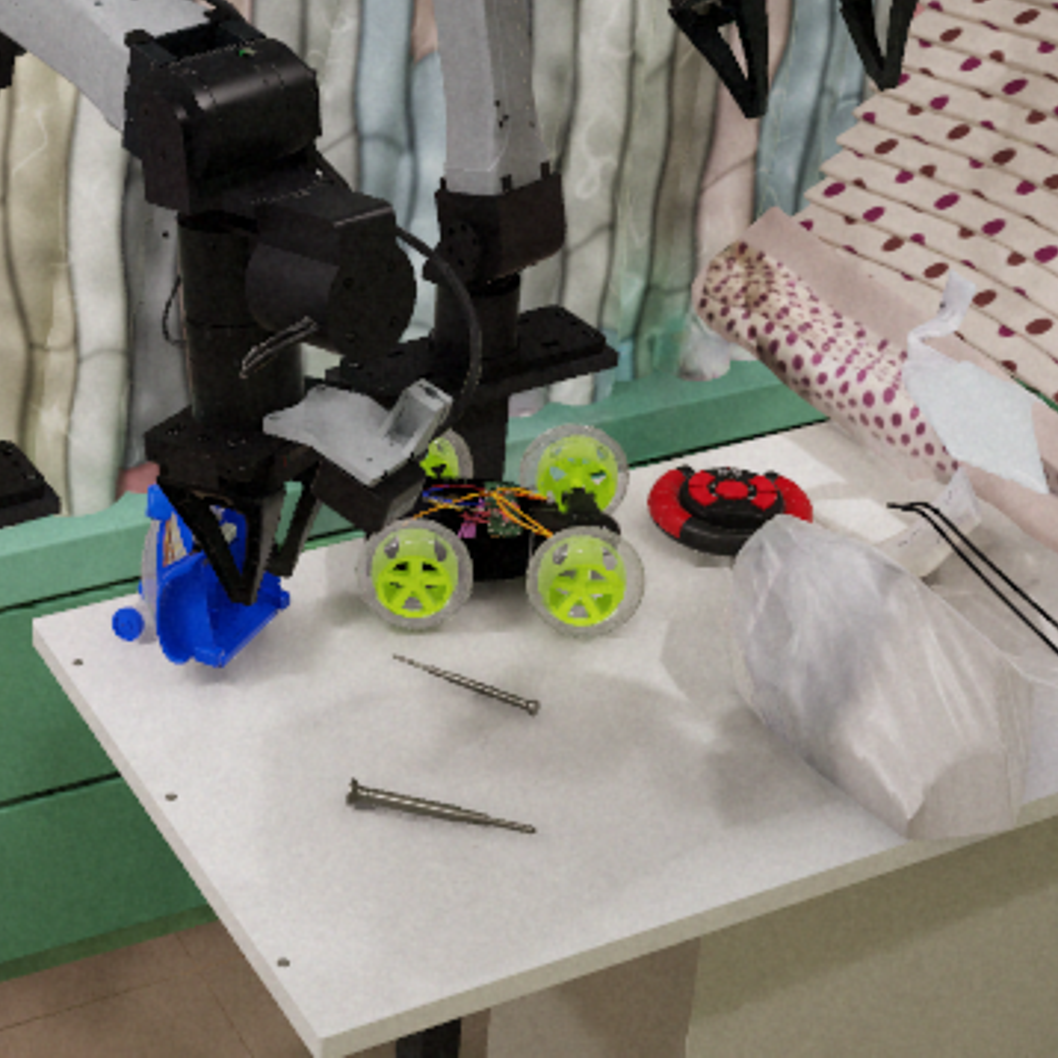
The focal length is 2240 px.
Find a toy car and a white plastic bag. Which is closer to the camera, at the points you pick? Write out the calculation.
Toy car: pixel (492, 539), depth ≈ 138.0 cm
White plastic bag: pixel (861, 675), depth ≈ 123.5 cm
Depths: 123.5 < 138.0
Closer: white plastic bag
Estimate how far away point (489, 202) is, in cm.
156.1
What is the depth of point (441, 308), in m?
1.642
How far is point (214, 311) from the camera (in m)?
1.086
